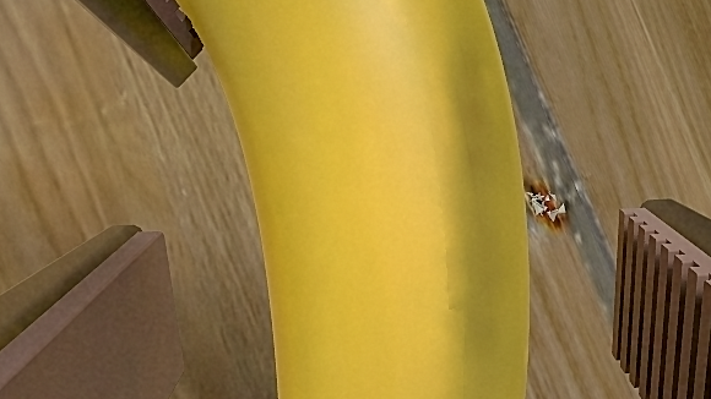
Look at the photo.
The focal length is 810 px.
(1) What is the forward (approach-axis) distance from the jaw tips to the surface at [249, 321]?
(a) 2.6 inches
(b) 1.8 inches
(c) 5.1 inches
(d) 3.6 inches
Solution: c
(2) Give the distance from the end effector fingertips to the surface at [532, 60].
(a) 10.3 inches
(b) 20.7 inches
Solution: a
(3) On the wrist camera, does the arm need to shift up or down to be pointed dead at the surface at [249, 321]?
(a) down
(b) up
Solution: a
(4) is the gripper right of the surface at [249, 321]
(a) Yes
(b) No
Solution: a
